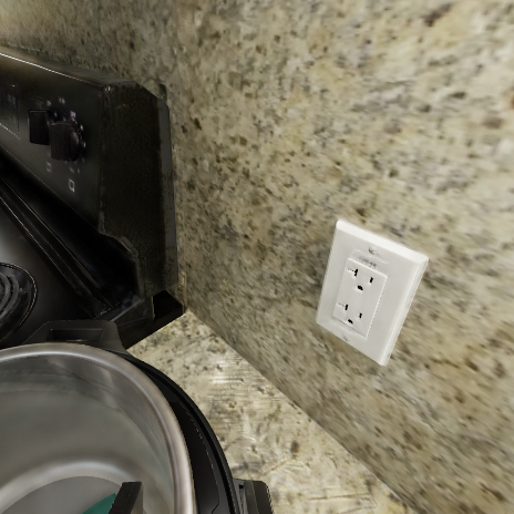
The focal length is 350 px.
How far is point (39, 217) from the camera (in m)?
0.652
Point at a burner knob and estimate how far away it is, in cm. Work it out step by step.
Position in the image: (61, 147)
Opposite edges: (64, 121), (64, 160)
Size in pixels = 160 − 121 = 39 px
True size ≈ 4.3 cm
Distance = focal length × true size ÷ size in pixels = 350 × 4.3 ÷ 39 = 38.6 cm
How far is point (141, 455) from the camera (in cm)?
26.5
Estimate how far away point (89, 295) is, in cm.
49.7
